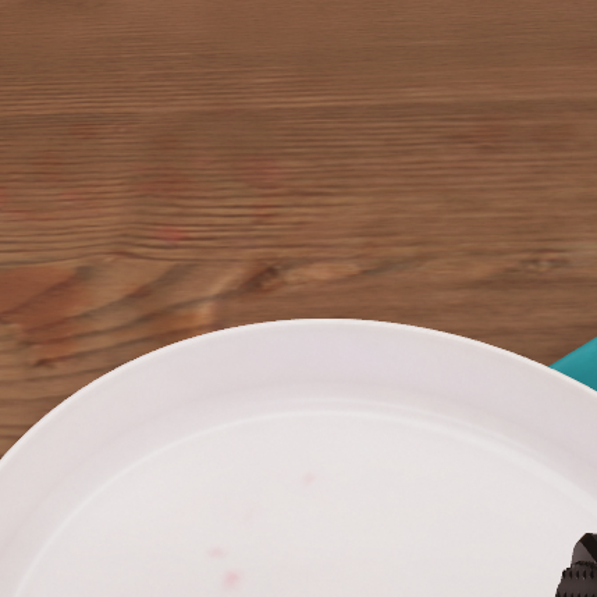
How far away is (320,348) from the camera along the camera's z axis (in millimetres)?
316

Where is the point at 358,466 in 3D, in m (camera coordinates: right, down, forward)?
(0.014, 0.040, 0.310)

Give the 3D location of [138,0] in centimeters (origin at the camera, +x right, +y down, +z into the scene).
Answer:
(-6.7, -12.4, 53.7)

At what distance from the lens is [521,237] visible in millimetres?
421

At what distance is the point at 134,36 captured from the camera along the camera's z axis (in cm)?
51.4

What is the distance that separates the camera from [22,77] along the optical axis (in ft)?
1.607

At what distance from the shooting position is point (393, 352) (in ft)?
1.043

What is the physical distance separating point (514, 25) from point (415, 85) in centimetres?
6.1

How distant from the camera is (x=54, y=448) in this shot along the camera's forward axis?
28.6 centimetres

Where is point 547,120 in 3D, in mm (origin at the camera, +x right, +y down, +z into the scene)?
(87, -63, 472)

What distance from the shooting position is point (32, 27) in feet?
1.704

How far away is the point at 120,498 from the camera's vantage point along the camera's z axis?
0.968ft

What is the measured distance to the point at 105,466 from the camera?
0.979ft
